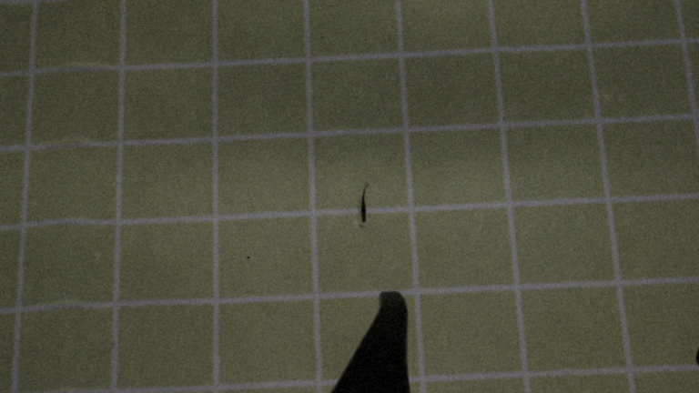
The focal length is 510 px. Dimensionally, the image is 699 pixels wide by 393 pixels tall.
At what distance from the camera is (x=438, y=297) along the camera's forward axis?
0.237 meters

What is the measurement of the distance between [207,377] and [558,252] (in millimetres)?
174

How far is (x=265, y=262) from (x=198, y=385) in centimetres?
6.3

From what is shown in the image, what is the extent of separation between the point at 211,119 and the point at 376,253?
10.5 cm

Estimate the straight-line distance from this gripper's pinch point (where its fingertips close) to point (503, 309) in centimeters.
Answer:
12.0

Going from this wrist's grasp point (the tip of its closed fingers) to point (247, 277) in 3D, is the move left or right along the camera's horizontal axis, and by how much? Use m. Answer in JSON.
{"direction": "left", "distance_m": 0.097}

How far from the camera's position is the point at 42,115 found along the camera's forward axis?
0.254 meters

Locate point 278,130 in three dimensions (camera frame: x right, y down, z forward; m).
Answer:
(-0.035, -0.033, 0.251)

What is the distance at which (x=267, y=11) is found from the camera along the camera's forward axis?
26.1cm

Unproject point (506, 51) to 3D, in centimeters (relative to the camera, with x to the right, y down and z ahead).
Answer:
(7.9, -7.3, 25.5)

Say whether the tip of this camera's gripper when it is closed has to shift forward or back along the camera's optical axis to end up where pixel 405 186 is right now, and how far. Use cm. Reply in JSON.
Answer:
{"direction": "forward", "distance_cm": 12.5}

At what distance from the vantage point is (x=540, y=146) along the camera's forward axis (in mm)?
247

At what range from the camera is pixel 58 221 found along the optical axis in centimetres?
24.5

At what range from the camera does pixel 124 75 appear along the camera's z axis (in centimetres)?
25.7

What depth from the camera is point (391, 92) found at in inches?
9.96

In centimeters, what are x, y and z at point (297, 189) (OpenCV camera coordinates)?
(-2.5, -0.3, 24.6)

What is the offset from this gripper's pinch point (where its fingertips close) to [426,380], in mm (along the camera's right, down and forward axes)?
(-13, 54, 111)

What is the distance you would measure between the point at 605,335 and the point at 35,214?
10.92 inches

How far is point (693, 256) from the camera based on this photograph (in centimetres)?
23.8

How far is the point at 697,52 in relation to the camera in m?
0.253

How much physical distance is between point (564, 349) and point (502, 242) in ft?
0.183

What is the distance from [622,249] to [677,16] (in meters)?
0.123
